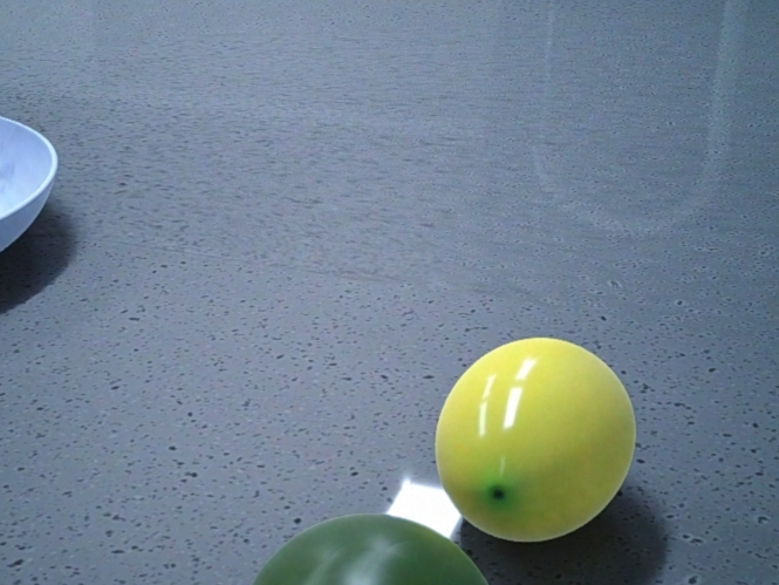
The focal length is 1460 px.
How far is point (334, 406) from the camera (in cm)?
51.2
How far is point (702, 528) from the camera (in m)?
0.443
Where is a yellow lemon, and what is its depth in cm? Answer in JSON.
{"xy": [555, 444], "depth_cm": 39.9}
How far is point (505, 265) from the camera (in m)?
0.627
